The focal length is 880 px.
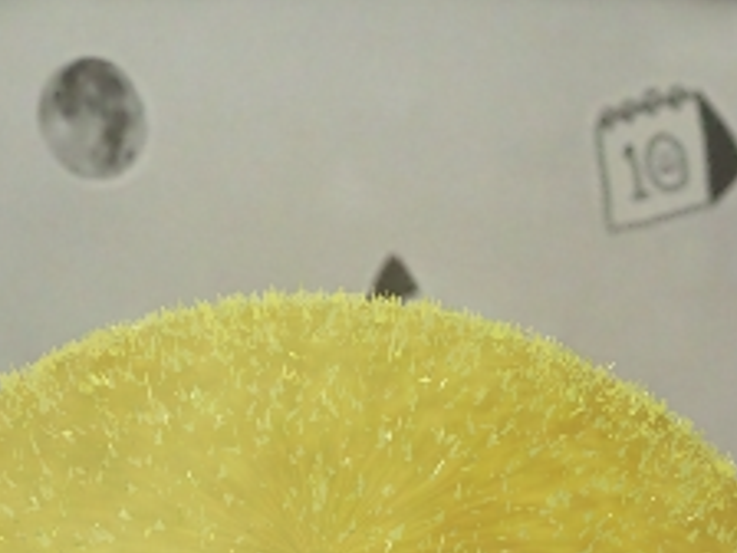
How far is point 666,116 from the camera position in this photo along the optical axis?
0.779 ft

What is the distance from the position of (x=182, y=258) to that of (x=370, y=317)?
0.563ft

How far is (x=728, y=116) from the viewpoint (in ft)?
0.763

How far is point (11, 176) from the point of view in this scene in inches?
11.57

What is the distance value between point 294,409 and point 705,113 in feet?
0.587

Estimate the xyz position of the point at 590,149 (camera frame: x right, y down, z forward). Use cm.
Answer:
(6.4, -3.7, 24.6)

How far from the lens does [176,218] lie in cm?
28.5

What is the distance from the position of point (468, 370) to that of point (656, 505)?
30 millimetres

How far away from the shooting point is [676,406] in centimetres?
26.6

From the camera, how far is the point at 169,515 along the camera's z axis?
0.090 meters

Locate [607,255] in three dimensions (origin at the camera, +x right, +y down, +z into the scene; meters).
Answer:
(0.071, -0.007, 0.255)

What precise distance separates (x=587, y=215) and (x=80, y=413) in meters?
0.181

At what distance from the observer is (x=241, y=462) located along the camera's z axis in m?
0.095

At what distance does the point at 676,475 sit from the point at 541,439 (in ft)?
0.073

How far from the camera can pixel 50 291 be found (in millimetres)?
307

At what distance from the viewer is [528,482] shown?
0.100 meters

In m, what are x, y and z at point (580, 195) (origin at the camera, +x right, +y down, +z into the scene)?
(0.062, -0.024, 0.251)
